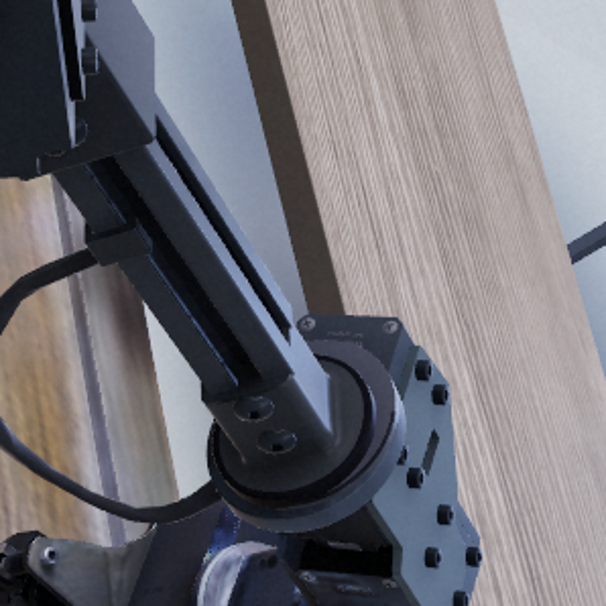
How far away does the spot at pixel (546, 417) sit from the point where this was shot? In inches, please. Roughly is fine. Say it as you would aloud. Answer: thirty-one inches
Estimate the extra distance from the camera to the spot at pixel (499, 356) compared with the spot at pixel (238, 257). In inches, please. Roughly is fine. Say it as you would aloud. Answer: twelve inches
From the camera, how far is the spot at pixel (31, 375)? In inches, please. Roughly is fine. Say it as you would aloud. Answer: thirty-two inches
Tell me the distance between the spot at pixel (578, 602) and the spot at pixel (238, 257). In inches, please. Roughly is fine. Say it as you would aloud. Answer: twelve inches
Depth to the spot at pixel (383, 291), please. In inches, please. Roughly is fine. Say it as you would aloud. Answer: thirty inches
